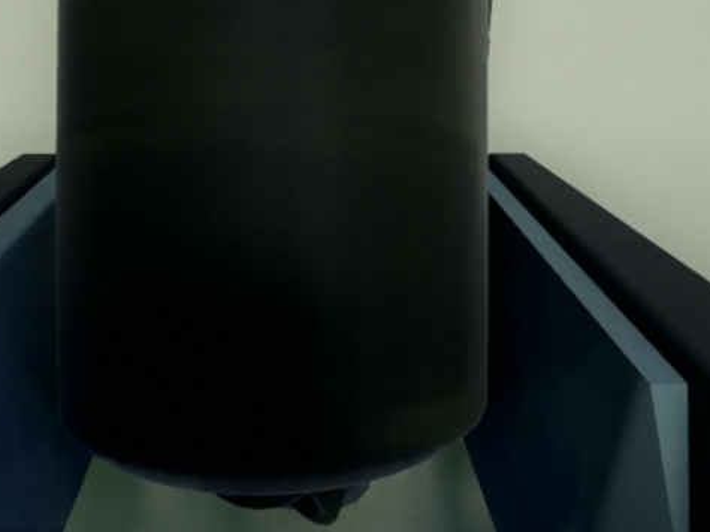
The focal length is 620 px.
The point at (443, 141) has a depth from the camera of 45 mm.
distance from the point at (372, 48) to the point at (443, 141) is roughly 8 mm
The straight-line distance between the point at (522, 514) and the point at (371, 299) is 25 mm.
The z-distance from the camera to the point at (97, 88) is 42 mm.
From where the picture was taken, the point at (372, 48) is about 41 mm away.
